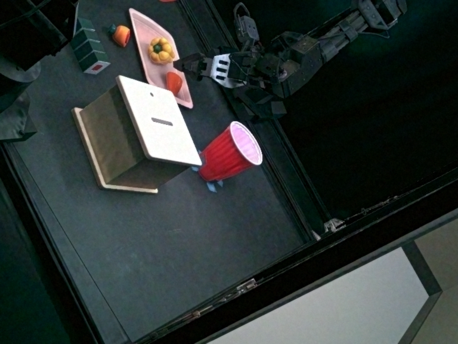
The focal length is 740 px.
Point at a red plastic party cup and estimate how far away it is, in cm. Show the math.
Position in the image: (225, 155)
Edge pixels: (203, 177), (253, 136)
Size in the image = sqrt((253 - 203)^2 + (177 - 136)^2) = 65 px
Physical size ≈ 13.5 cm
Depth = focal length * physical size / size in the image = 740 * 13.5 / 65 = 153.7 cm
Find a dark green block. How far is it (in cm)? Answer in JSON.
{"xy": [97, 64], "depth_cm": 129.4}
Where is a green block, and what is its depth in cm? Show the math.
Position in the image: (87, 46)
Edge pixels: (74, 54), (101, 45)
Size in the image = sqrt((101 - 74)^2 + (54 - 45)^2) = 28 px
Physical size ≈ 5.1 cm
Depth = focal length * physical size / size in the image = 740 * 5.1 / 28 = 134.8 cm
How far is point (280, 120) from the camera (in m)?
1.962
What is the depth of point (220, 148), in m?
1.428
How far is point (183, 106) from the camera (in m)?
1.561
